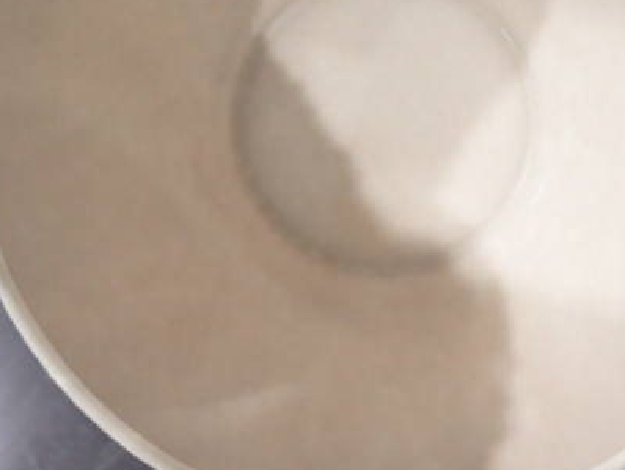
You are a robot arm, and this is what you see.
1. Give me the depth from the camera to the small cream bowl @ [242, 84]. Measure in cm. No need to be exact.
12 cm
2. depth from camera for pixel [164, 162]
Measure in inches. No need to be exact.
5 in
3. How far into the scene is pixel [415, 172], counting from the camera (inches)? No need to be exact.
5 in
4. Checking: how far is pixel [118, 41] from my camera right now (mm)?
105 mm
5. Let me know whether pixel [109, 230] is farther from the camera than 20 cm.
no
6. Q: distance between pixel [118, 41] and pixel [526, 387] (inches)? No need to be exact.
3 in
